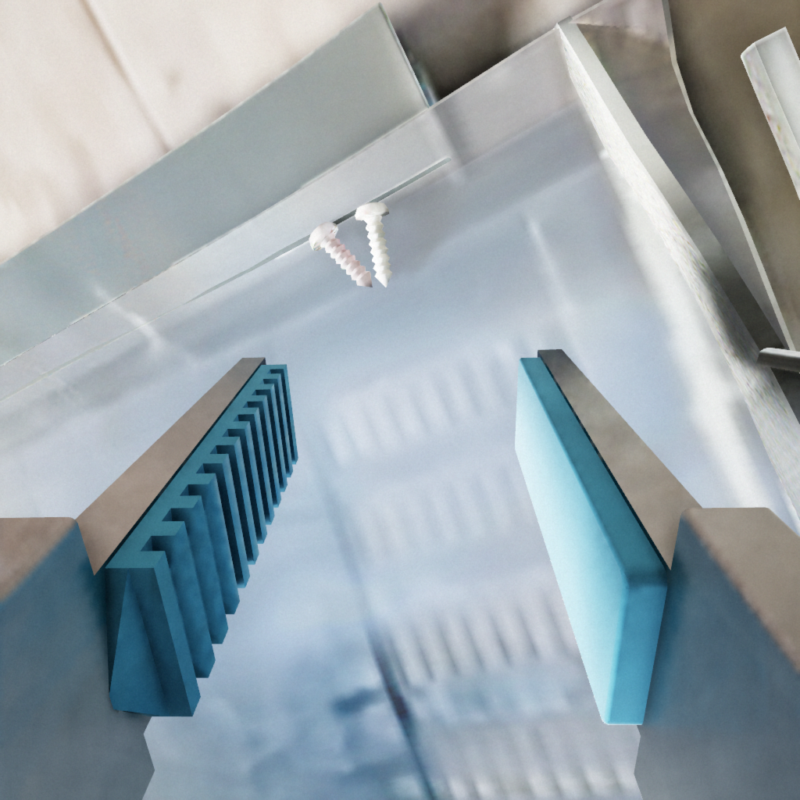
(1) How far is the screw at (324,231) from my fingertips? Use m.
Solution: 0.053 meters
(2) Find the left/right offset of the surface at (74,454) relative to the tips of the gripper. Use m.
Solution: Left by 0.096 meters
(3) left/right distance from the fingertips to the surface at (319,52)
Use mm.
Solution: Left by 17 millimeters
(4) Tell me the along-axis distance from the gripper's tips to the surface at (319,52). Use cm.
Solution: 4.1 centimeters
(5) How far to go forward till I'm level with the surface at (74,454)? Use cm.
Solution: 6.0 centimeters
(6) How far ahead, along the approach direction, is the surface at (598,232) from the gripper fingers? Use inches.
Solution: 1.2 inches
